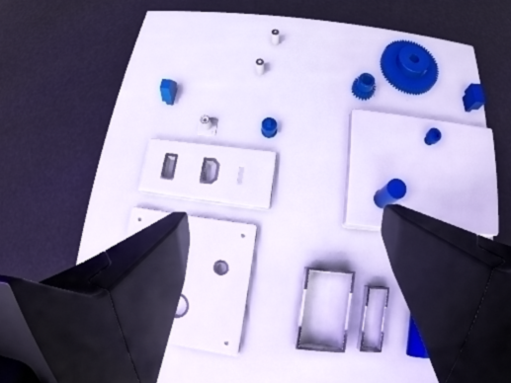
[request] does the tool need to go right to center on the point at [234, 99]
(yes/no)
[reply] no
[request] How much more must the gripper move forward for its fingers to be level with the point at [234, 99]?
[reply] 24.6 centimeters
